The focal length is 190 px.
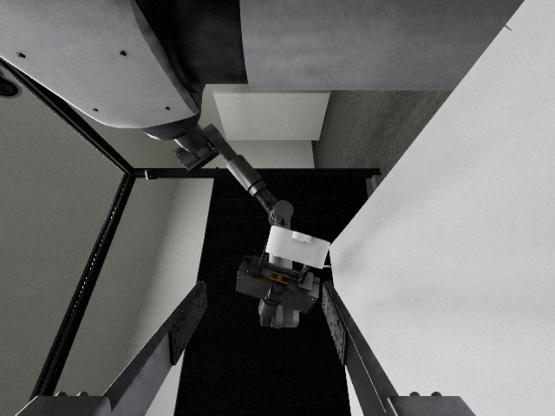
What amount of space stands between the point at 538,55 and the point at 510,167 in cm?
7.8

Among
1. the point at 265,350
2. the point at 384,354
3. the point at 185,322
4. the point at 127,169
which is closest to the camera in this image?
the point at 185,322

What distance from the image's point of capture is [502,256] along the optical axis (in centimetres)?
15.8

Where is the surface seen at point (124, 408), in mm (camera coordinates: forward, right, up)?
(76, -61, -79)

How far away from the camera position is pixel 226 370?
1.109 meters

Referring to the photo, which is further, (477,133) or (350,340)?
(477,133)

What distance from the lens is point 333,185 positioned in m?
1.741

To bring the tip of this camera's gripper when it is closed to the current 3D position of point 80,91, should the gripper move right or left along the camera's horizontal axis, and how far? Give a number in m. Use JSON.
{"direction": "left", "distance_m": 0.327}

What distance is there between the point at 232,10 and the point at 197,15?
51mm

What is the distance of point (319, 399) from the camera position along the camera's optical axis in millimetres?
1101

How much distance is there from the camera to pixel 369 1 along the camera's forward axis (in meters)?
0.262

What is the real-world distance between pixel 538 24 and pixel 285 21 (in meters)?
0.255

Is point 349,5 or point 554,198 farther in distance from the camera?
point 349,5

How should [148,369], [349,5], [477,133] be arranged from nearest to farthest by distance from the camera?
[148,369] → [477,133] → [349,5]

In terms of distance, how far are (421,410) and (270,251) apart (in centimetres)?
15.5

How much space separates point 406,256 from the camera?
0.277m

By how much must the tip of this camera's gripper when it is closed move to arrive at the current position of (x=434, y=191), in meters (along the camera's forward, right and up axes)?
(0.068, 0.196, 0.090)

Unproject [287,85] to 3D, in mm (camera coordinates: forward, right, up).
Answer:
(347, 18, 221)

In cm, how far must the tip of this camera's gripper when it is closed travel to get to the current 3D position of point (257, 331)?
130.6

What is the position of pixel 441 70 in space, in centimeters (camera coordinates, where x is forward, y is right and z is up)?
(31.4, 26.8, 22.4)

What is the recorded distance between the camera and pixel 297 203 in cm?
163.2

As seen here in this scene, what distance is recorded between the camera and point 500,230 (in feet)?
0.524

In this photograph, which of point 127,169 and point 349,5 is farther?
point 127,169

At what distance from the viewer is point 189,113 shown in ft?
1.306

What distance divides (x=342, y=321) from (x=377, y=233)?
28.3 cm

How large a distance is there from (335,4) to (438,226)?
1.049ft

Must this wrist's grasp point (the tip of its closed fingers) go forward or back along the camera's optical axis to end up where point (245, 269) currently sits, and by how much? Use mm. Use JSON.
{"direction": "forward", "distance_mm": 229}
